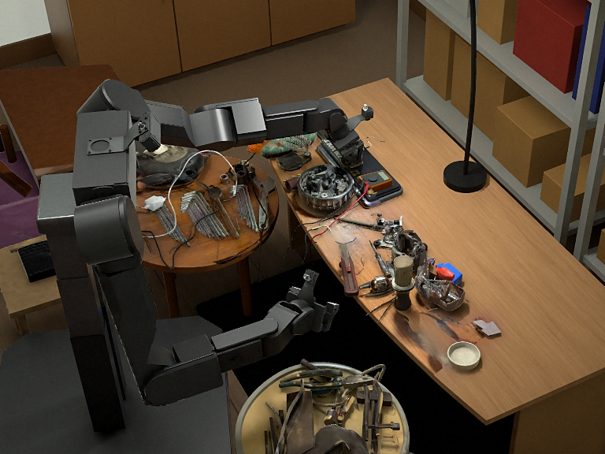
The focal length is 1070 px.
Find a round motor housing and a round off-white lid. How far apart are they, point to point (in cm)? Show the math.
Round motor housing: pixel (335, 195), depth ≈ 284.5 cm
Round off-white lid: pixel (467, 353), depth ≈ 248.8 cm
Gap in the image plane ≈ 48.0 cm
Depth gap = 284.5 - 248.8 = 35.7 cm
Total distance = sqrt(gap in the image plane^2 + depth gap^2) = sqrt(48.0^2 + 35.7^2) = 59.8 cm
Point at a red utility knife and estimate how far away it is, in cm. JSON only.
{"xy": [353, 291], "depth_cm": 264.3}
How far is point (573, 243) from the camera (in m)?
3.56
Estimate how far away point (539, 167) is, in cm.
356.9
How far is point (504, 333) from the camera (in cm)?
254.2
